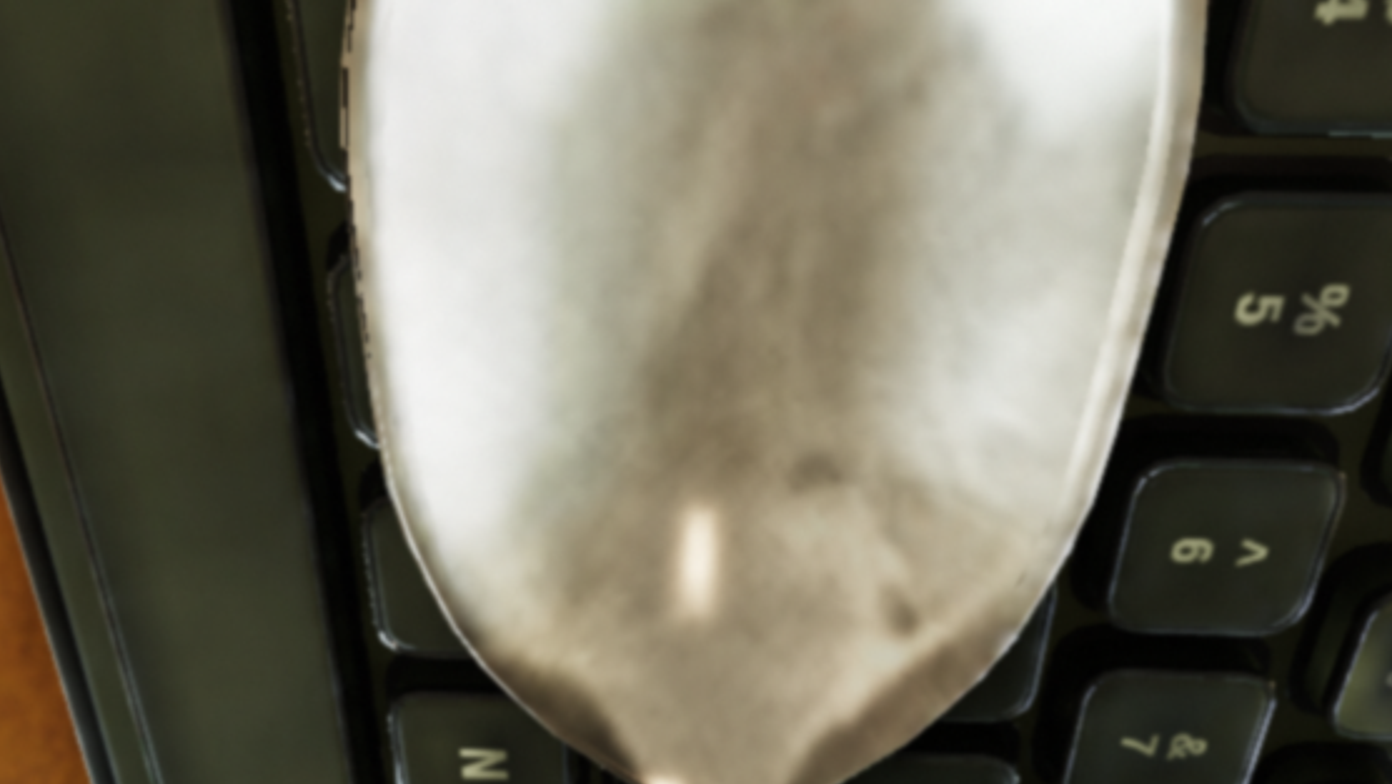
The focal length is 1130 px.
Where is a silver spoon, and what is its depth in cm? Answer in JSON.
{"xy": [862, 61], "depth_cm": 5.5}
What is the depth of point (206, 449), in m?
0.085
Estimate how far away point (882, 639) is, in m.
0.073
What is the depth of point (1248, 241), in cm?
7.4
